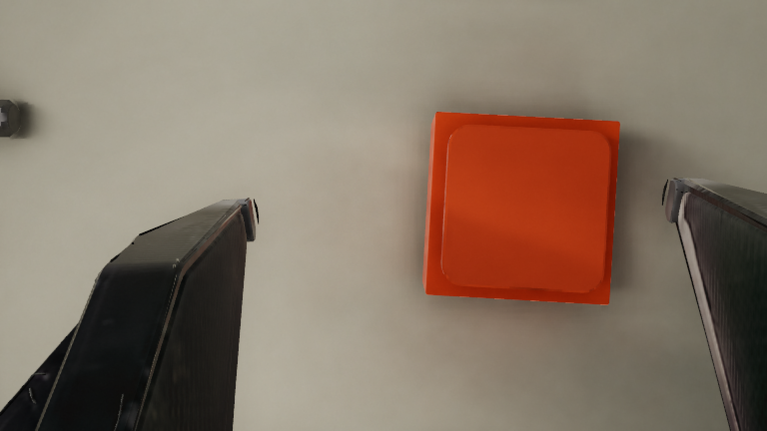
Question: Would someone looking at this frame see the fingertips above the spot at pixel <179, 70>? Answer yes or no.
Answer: No.

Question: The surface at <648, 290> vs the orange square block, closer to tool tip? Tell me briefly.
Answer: The orange square block is closer.

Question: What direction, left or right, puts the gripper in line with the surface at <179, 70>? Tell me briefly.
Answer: Easy: left.

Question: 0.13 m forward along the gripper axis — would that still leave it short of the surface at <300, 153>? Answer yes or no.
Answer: No

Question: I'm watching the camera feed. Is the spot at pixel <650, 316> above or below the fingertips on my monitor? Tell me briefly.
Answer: The spot at pixel <650, 316> appears below the fingertips in the camera image.

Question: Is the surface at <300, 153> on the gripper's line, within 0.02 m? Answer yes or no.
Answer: No

